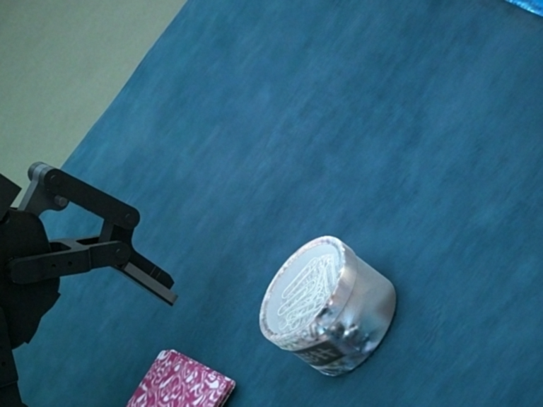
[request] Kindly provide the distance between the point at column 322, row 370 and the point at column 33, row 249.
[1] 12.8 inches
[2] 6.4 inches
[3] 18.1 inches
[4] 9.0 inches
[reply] 2
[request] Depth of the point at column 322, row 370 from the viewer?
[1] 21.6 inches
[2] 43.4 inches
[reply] 2
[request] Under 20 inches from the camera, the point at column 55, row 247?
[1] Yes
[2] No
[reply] 2
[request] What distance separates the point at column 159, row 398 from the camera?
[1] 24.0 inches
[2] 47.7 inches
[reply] 2
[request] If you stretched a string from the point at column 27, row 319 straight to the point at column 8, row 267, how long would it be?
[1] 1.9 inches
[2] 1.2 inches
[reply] 2
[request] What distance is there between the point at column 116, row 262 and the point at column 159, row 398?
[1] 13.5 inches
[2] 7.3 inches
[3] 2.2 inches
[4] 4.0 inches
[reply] 4
